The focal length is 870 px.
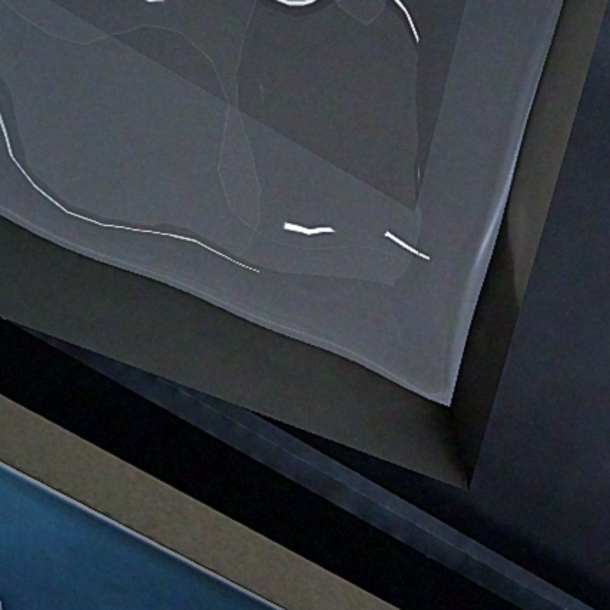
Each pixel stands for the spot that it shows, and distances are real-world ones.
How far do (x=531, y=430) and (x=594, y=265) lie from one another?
23.7 cm

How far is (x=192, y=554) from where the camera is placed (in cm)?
29.4

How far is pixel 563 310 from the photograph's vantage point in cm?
103.0

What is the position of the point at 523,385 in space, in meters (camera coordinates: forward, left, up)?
(1.081, -0.273, -0.101)

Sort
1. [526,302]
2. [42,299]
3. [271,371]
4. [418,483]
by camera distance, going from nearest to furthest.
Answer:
[42,299]
[271,371]
[526,302]
[418,483]

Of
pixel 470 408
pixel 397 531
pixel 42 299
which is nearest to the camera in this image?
pixel 42 299

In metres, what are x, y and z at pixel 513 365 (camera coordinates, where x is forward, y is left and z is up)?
(1.069, -0.257, -0.075)

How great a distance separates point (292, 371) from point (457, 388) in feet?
0.463

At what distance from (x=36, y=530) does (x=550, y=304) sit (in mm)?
837

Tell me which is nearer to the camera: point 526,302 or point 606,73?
point 606,73

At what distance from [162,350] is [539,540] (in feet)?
2.827

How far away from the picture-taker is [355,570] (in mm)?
1234

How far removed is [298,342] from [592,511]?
2.441 ft

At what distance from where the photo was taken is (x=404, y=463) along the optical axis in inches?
21.06

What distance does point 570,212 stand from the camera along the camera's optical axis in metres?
0.974

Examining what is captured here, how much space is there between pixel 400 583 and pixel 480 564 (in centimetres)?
33.2

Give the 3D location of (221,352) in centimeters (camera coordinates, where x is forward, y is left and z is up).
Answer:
(52.5, 5.1, -2.9)

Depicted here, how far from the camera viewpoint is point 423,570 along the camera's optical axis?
122.8cm

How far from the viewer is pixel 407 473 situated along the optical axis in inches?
45.32

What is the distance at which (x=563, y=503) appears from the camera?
1162 mm

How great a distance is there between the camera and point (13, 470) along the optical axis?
0.274 metres

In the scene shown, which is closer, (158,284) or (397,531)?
(158,284)

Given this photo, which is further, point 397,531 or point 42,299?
point 397,531
